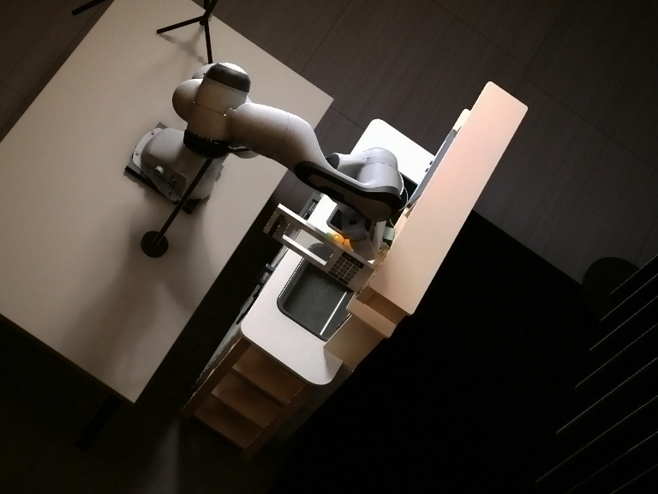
Q: How far does the microwave door located at [288, 234] lie from the point of view of this shot?
A. 266 cm
B. 428 cm
C. 165 cm
A: B.
Q: From this vantage point, how far off is the spot at [547, 438]?
A. 311 cm
B. 1547 cm
C. 531 cm
D. 907 cm
A: C.
Q: depth check: the spot at [437, 187] vs the spot at [334, 398], which is farther
A. the spot at [437, 187]
B. the spot at [334, 398]
A: B.
Q: What's the z-distance of the spot at [269, 66] from the camera?
A. 799 cm
B. 499 cm
C. 1281 cm
A: B.
Q: Depth of the spot at [102, 478] from the viewer?
A. 474 cm
B. 142 cm
C. 78 cm
D. 259 cm
A: A.
Q: What's the 3D distance the spot at [334, 398] to the microwave door located at [288, 234]?
A. 47 cm
B. 23 cm
C. 11 cm
D. 95 cm
A: D.
Q: Can you estimate how far the spot at [269, 66] is from the spot at [37, 354]?
A. 794 cm
B. 398 cm
C. 100 cm
D. 199 cm
A: C.
